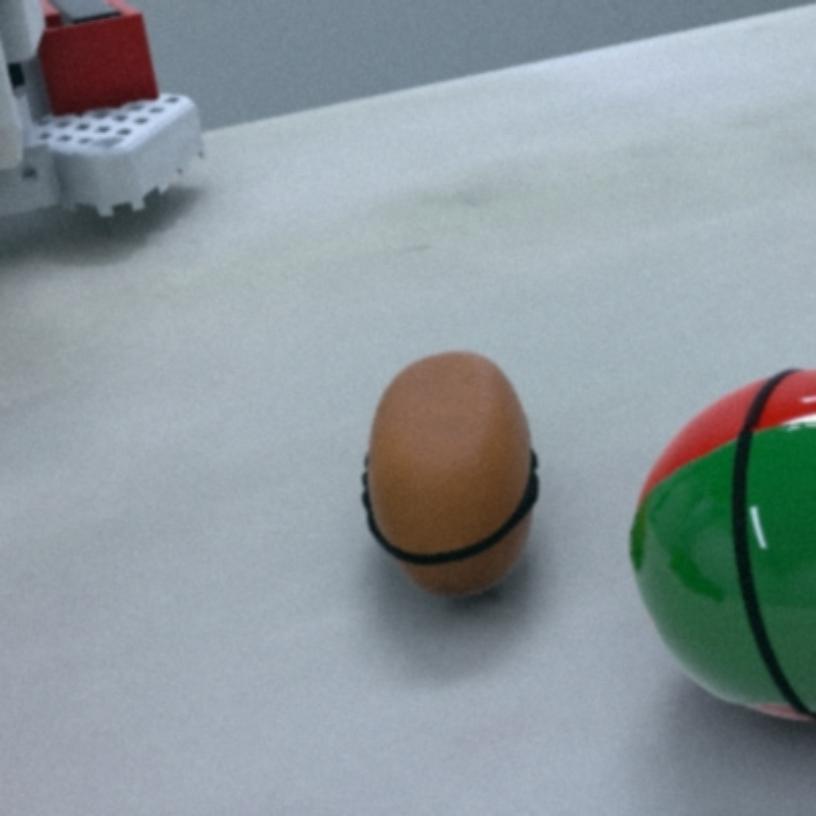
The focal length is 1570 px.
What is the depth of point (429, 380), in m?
0.22
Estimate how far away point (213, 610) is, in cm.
21.3
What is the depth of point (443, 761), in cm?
17.4
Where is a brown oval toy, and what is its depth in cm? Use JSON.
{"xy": [472, 445], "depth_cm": 19.8}
